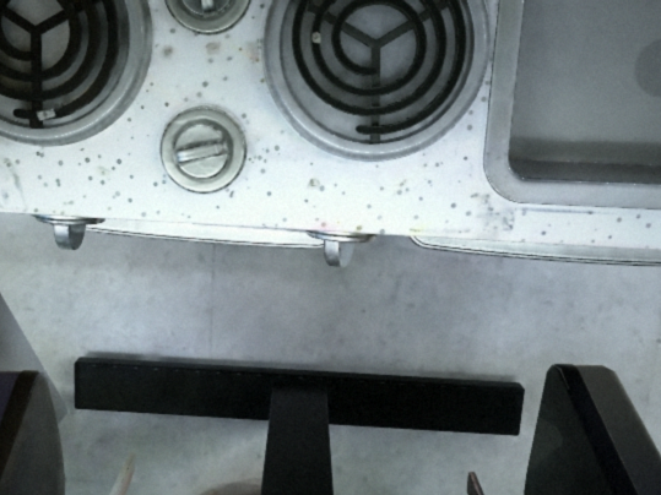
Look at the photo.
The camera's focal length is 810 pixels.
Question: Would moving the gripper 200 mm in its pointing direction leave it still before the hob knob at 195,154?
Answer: yes

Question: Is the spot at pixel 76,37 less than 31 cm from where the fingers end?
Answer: no

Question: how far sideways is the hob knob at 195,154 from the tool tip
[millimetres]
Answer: Should be 48 mm left.

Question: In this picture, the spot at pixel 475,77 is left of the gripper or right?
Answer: I'm going with right.

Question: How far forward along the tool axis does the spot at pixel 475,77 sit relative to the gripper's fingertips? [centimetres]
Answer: About 39.5 cm.

